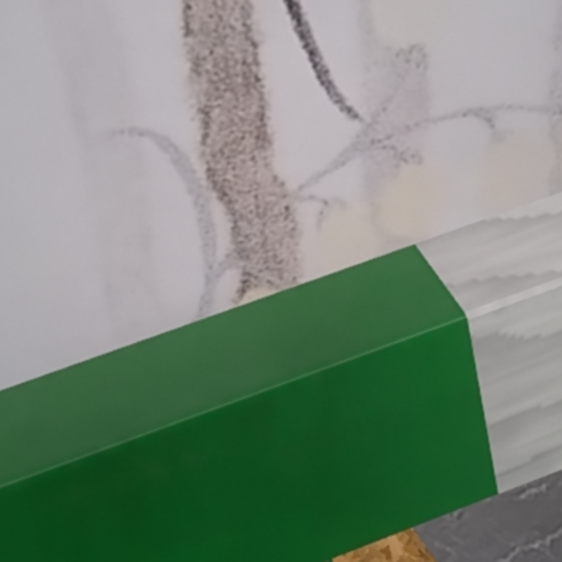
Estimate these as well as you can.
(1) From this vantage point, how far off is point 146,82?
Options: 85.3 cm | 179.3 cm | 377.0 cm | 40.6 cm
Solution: 40.6 cm
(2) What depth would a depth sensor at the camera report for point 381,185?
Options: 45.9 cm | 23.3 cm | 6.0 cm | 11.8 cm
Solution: 45.9 cm
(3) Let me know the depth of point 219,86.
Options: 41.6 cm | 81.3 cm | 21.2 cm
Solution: 41.6 cm
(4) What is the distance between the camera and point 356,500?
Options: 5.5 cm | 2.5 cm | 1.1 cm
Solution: 5.5 cm
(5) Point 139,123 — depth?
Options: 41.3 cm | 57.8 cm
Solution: 41.3 cm
